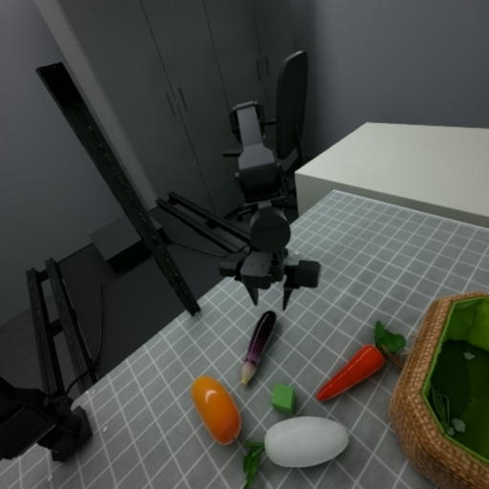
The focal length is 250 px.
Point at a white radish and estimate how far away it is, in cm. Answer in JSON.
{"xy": [318, 435], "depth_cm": 36.8}
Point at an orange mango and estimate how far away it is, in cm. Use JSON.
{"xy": [209, 390], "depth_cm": 44.4}
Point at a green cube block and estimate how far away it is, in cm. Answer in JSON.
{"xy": [279, 401], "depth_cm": 43.1}
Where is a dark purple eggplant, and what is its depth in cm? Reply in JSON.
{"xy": [268, 316], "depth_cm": 55.8}
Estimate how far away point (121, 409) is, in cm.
51.5
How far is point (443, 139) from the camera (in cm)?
106.4
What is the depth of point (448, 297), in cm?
42.2
